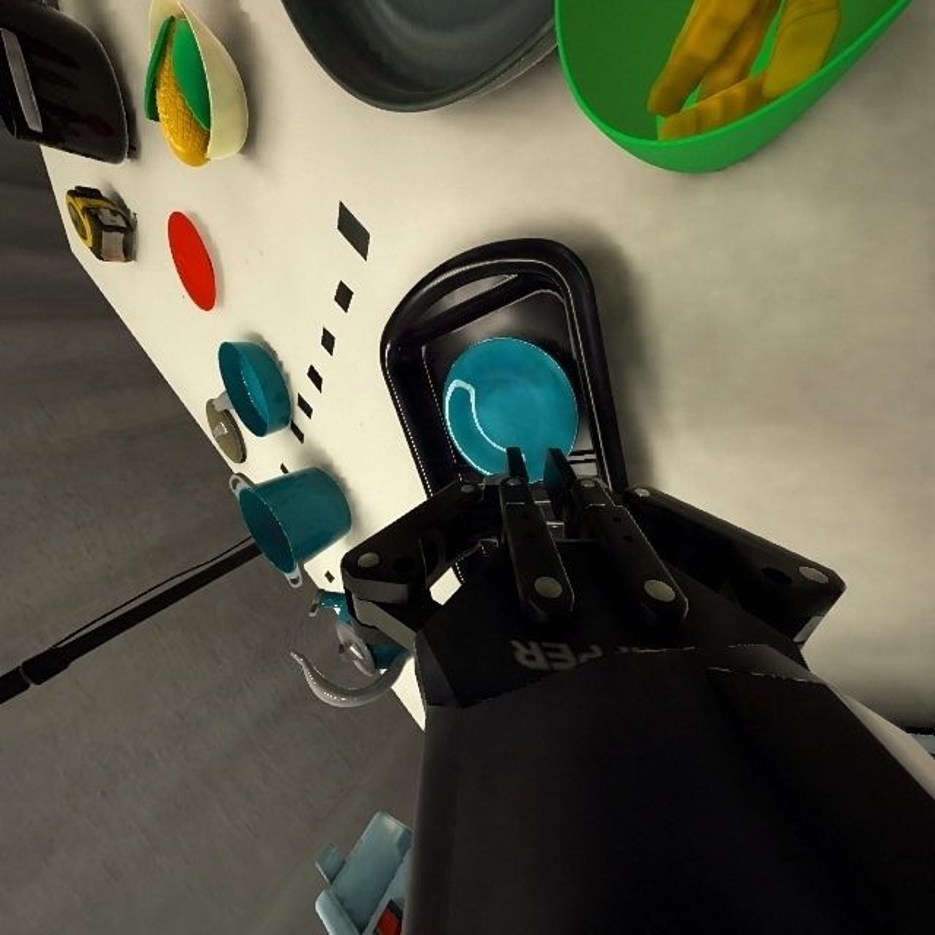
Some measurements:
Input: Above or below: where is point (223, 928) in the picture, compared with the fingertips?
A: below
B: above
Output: A
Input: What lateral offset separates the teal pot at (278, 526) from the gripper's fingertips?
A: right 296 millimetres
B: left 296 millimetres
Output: B
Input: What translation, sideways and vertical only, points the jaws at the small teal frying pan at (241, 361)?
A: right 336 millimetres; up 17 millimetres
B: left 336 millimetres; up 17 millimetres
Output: B
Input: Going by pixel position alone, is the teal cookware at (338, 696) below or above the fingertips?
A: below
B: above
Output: A
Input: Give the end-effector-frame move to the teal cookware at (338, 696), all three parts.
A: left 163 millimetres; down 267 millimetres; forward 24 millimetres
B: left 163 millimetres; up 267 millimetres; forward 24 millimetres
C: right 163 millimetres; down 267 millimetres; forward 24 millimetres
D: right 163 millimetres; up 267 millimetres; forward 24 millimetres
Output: A
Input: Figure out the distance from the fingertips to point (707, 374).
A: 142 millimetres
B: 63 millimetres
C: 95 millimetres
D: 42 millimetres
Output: C
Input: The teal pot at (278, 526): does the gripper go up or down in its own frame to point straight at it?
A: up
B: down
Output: B
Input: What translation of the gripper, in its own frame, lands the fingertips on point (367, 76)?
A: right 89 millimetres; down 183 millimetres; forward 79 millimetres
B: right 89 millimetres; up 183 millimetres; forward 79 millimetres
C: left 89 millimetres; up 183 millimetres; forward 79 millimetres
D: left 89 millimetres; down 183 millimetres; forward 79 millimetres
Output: C
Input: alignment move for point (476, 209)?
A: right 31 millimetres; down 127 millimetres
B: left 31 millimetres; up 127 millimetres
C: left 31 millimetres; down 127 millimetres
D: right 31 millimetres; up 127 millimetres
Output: B
